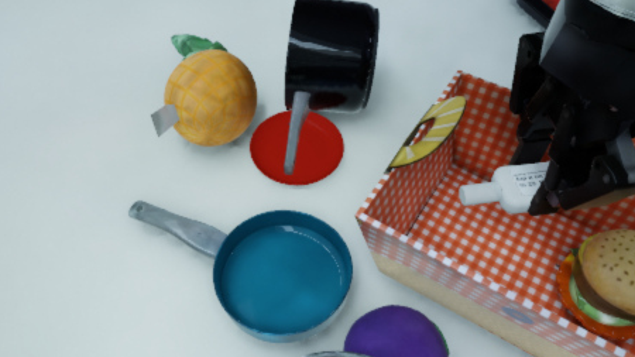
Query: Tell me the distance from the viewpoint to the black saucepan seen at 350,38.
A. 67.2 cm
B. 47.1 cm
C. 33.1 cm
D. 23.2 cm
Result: B. 47.1 cm
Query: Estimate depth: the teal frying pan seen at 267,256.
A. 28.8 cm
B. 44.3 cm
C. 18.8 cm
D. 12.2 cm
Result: B. 44.3 cm
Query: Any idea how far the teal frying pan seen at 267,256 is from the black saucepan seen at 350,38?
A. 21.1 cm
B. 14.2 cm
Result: A. 21.1 cm
